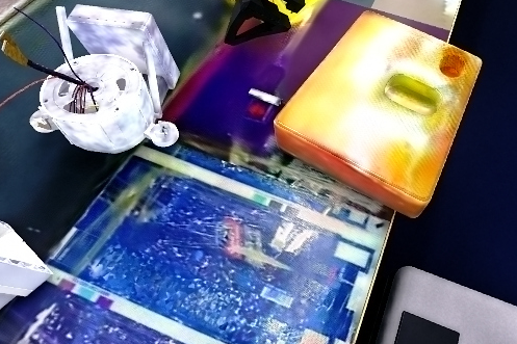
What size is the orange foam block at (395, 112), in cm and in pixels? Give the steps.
Real size ≈ 21.9 cm
Edge pixels: (313, 72), (452, 141)
Apparent size = √((452 − 313)² + (141 − 72)²) = 155 px
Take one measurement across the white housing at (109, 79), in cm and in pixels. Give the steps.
Real size ≈ 19.0 cm
Edge pixels: (101, 151), (118, 9)
Apparent size = √((118 − 101)² + (151 − 9)²) = 143 px
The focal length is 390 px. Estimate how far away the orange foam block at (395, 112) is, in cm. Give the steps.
Depth = focal length × real size / apparent size = 390 × 21.9 / 155 = 55.1 cm
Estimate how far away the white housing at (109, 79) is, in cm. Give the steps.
Depth = focal length × real size / apparent size = 390 × 19.0 / 143 = 51.8 cm
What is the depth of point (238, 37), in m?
0.460
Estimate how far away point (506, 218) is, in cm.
137.8
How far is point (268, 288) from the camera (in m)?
0.473
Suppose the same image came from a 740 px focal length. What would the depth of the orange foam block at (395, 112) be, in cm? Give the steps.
Depth = focal length × real size / apparent size = 740 × 21.9 / 155 = 104.6 cm
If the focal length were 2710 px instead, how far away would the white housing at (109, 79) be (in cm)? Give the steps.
Depth = focal length × real size / apparent size = 2710 × 19.0 / 143 = 360.1 cm
